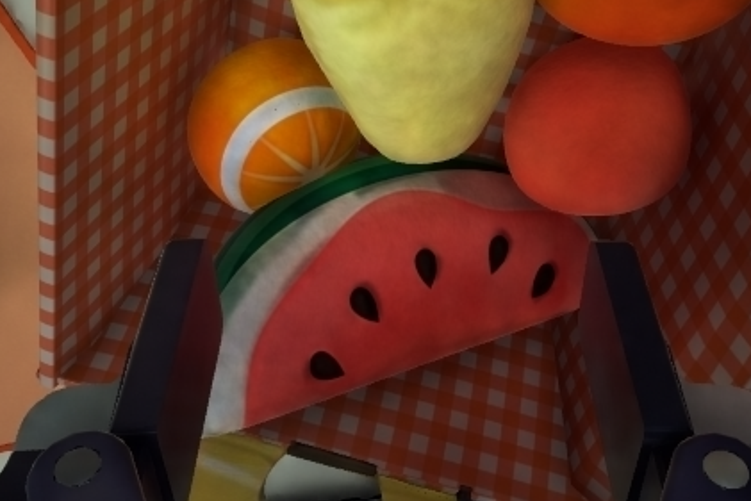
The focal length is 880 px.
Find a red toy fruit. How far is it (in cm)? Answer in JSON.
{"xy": [573, 132], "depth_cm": 22.9}
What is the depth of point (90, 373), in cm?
25.3
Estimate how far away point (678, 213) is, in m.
0.243
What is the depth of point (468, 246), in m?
0.252
